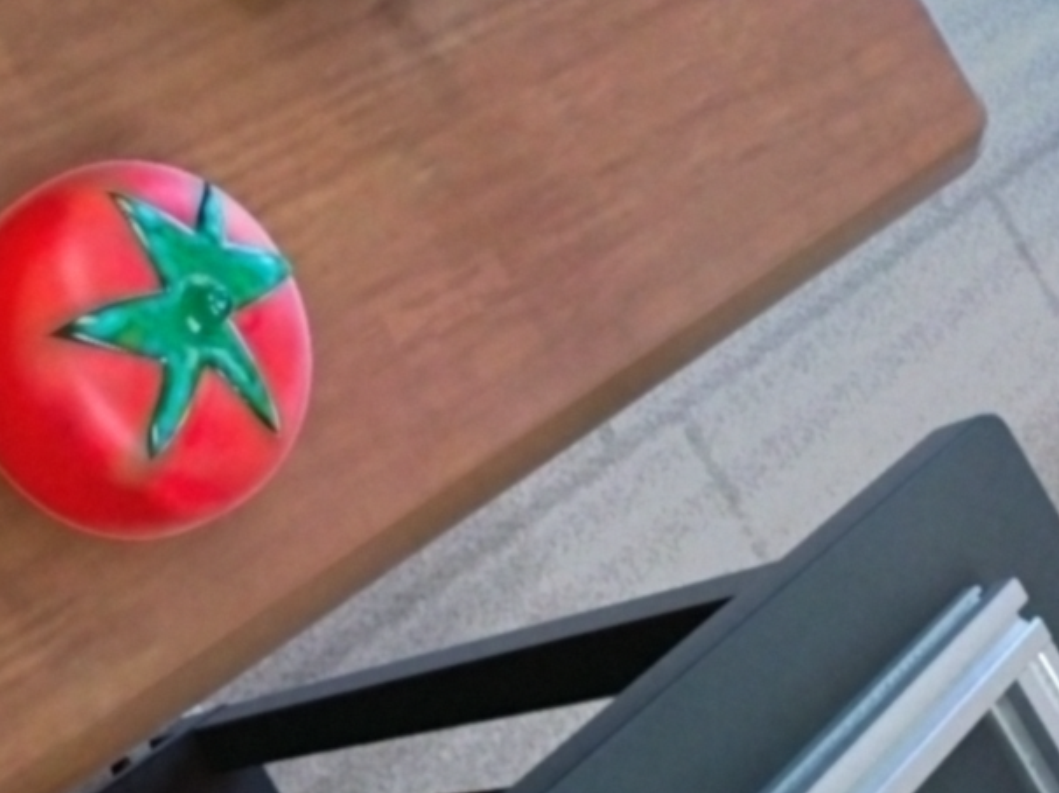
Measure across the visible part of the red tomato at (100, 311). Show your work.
True size ≈ 5.7 cm
Opposite edges: (15, 203), (247, 497)
Apparent size = sqrt((247 - 15)^2 + (497 - 203)^2) = 375 px
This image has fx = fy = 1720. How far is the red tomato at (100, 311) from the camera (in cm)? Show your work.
Distance = focal length * true size / apparent size = 1720 * 5.7 / 375 = 26.1 cm
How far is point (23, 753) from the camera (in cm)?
27.2
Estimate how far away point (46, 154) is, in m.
0.31
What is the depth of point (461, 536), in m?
1.25
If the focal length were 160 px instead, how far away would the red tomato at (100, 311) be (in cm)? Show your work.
Distance = focal length * true size / apparent size = 160 * 5.7 / 375 = 2.4 cm
